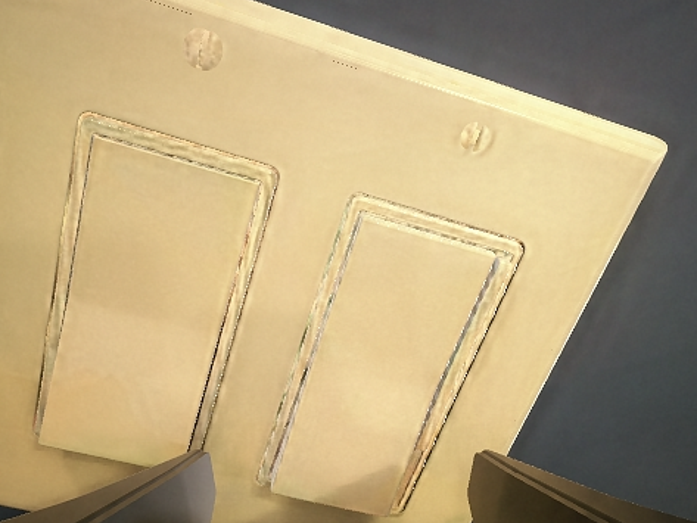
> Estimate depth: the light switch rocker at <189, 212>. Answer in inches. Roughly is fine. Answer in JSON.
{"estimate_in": 4}
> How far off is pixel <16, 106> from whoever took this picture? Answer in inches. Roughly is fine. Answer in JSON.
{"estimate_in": 4}
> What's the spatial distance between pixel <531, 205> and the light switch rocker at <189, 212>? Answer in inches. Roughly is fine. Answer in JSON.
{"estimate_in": 2}
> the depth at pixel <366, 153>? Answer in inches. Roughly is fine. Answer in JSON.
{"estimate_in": 4}
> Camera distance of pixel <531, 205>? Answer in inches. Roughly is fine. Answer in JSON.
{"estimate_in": 4}
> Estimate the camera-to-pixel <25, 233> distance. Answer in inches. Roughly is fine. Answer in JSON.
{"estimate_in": 4}
